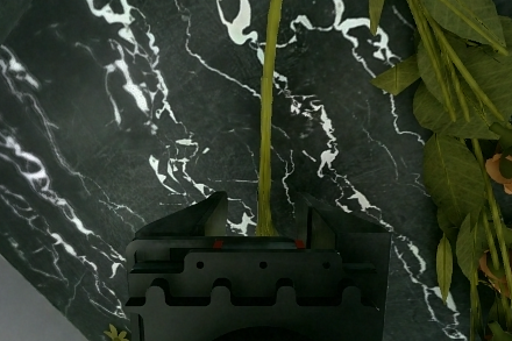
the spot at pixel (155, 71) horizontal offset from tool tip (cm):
left by 7.1
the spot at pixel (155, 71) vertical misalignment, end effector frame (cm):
up by 8.9
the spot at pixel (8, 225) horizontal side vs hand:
left
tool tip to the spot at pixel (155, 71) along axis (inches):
1.6
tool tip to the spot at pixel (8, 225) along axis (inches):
4.5
